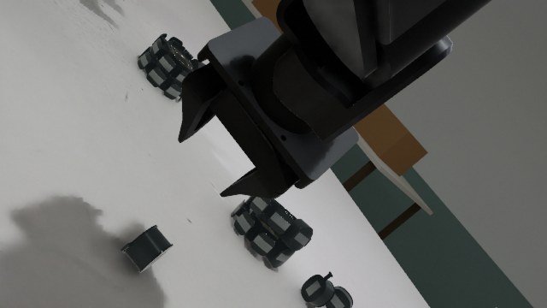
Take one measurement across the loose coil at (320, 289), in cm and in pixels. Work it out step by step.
Physical span ≈ 3.8 cm
Edges: (301, 294), (334, 287)
Span in the image = √((334 - 301)² + (294 - 287)²) = 34 px
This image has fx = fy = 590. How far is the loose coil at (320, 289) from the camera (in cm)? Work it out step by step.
Distance = focal length × physical span / span in the image = 590 × 3.8 / 34 = 65.9 cm
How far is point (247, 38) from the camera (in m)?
0.362
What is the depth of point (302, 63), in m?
0.304
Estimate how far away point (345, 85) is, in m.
0.313
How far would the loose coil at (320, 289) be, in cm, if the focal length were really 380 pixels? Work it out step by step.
Distance = focal length × physical span / span in the image = 380 × 3.8 / 34 = 42.5 cm
